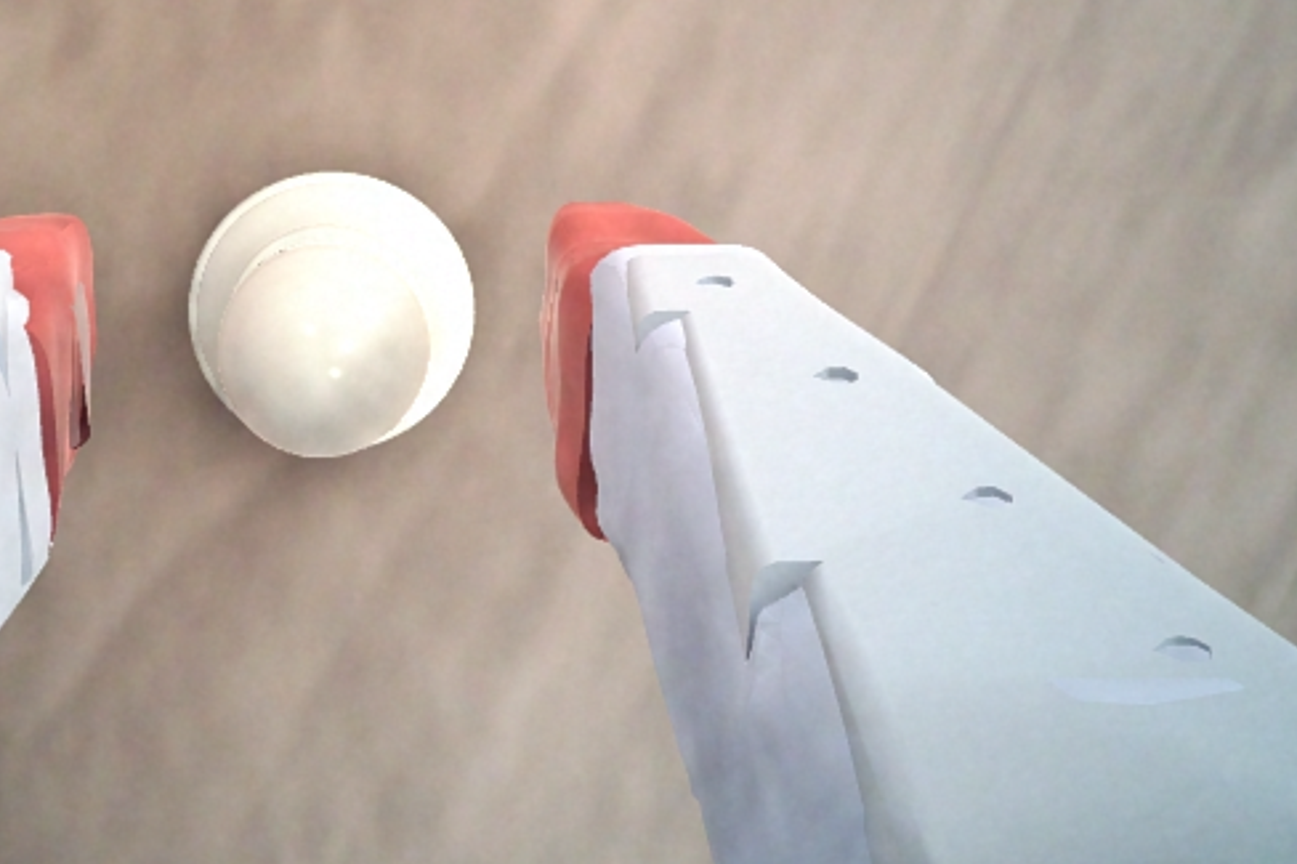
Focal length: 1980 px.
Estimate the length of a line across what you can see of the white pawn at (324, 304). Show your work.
Real size ≈ 1.9 cm
Endpoints: (231, 211), (430, 410)
Apparent size = √((430 - 231)² + (410 - 211)²) = 281 px
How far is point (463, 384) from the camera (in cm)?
14.1
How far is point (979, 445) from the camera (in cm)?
7.3
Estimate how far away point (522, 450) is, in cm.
14.1
